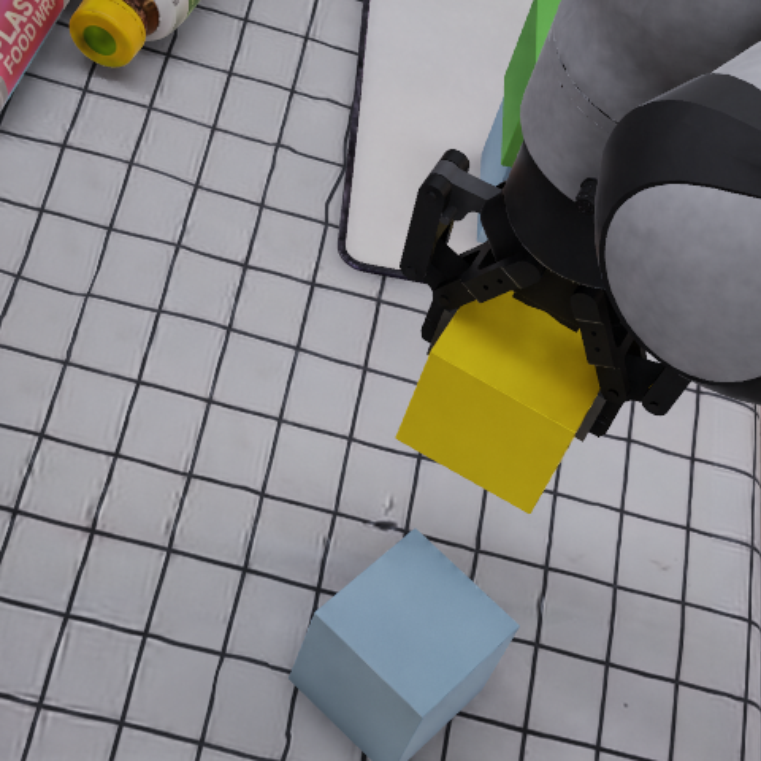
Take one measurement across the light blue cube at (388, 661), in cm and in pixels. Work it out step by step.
Real size ~ 9.7 cm
Edge pixels: (331, 720), (469, 578)
Size in the image = sqrt((469 - 331)**2 + (720 - 578)**2) = 198 px
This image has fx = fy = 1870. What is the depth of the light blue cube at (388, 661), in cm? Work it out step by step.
Depth = focal length * real size / size in the image = 1870 * 9.7 / 198 = 91.6 cm
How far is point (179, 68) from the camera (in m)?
1.12
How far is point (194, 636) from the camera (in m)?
0.91
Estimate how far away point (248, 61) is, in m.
1.14
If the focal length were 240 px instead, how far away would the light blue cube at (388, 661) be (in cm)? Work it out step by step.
Depth = focal length * real size / size in the image = 240 * 9.7 / 198 = 11.8 cm
